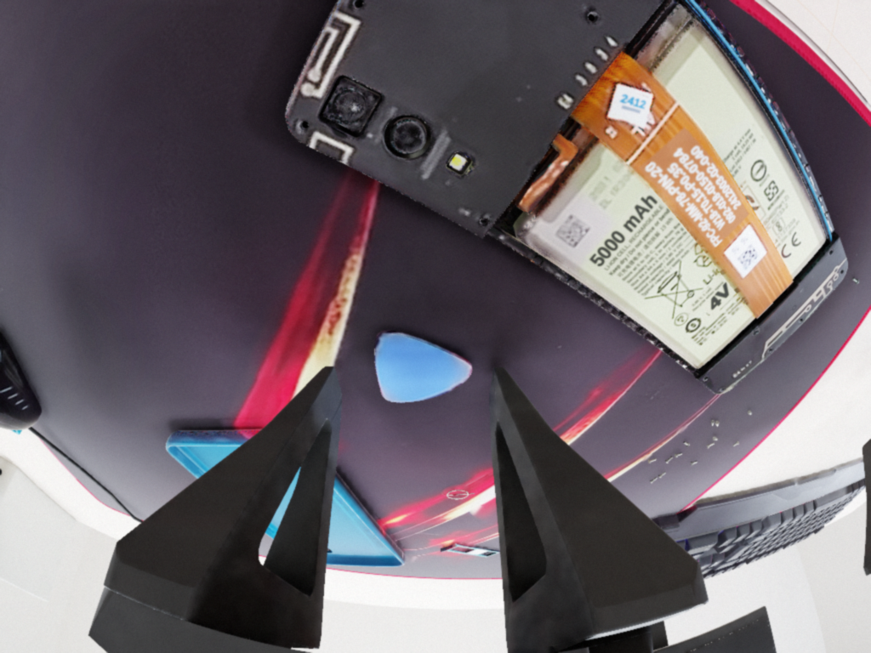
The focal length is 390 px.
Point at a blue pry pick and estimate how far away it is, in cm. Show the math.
Location: (435, 370)
Opposite edges: (375, 366), (472, 366)
Span in the image = 472 - 375 = 97 px
Physical span ~ 2.9 cm
Distance from the camera = focal length * physical span / span in the image = 390 * 2.9 / 97 = 11.7 cm
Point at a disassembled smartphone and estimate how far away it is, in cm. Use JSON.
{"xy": [718, 381], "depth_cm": 11.0}
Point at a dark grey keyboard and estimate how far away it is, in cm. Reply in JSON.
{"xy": [801, 509], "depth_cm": 23.0}
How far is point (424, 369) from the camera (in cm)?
11.4
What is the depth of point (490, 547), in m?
0.232
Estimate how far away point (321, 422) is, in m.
0.092
